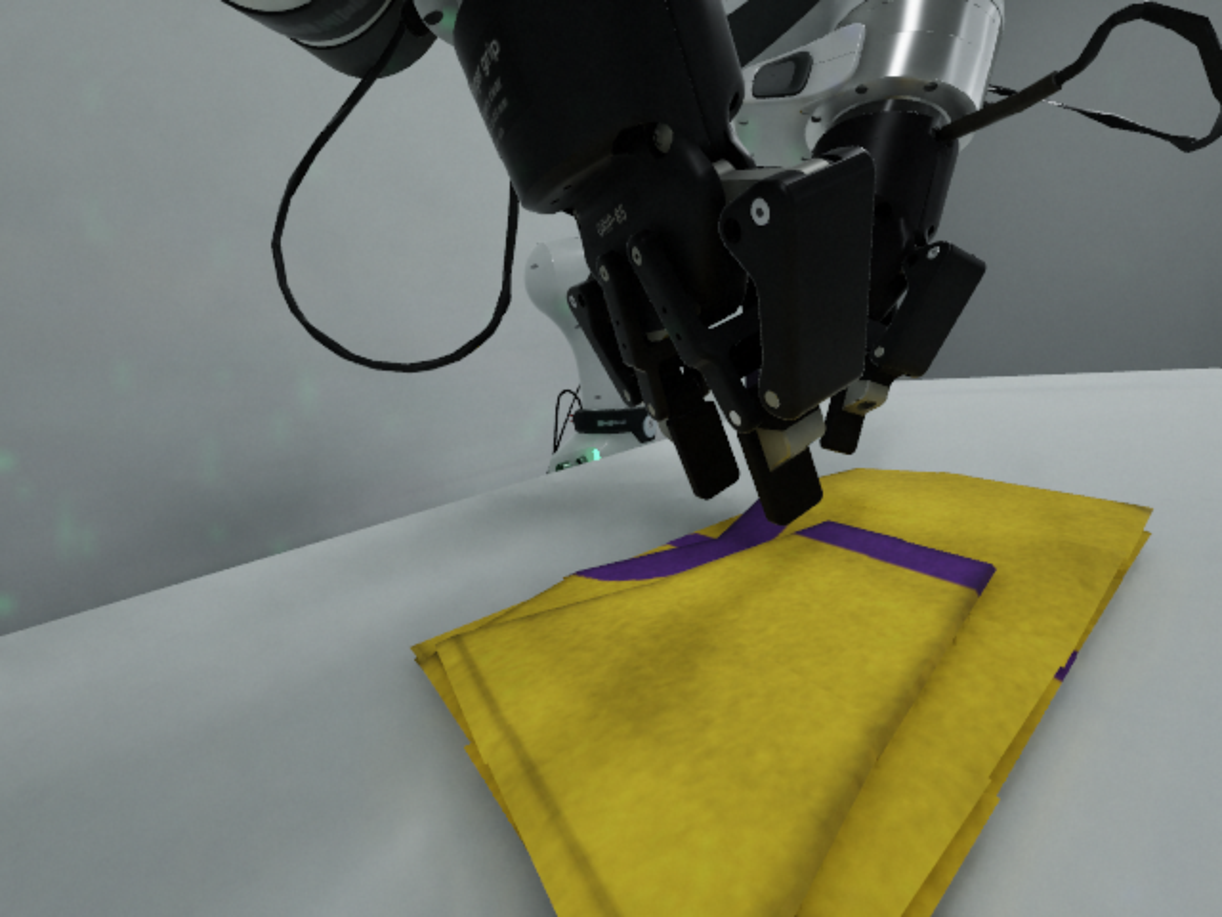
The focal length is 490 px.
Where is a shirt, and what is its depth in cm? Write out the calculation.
Location: (736, 669)
Edge pixels: (437, 692), (1055, 692)
Span in pixels = 1055 - 437 = 618 px
Physical span ~ 15.4 cm
Depth = focal length * physical span / span in pixels = 490 * 15.4 / 618 = 12.2 cm
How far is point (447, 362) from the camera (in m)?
0.235
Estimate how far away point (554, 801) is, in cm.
9.4
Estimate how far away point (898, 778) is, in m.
0.097
